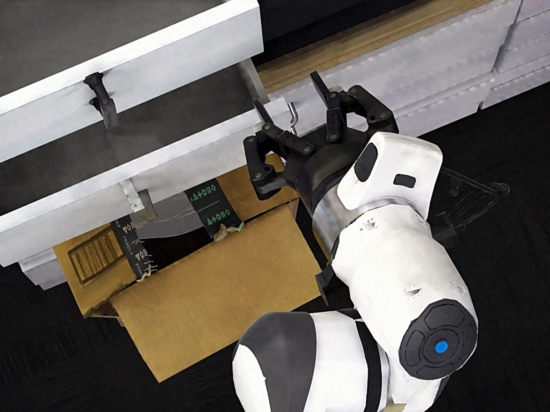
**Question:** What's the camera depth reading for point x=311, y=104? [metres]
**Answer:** It's 2.71 m away.

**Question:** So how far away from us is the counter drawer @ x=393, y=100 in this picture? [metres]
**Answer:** Roughly 2.94 m.

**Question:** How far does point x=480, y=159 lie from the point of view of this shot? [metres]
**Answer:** 3.39 m.

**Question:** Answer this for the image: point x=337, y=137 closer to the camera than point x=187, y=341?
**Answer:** yes

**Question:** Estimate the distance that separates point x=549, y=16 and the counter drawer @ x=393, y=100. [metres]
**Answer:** It's about 0.28 m.

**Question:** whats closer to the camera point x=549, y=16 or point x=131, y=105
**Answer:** Point x=131, y=105, it seems.

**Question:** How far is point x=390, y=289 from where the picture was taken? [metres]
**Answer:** 1.62 m.

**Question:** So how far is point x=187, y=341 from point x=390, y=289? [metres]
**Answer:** Somewhere around 0.66 m.

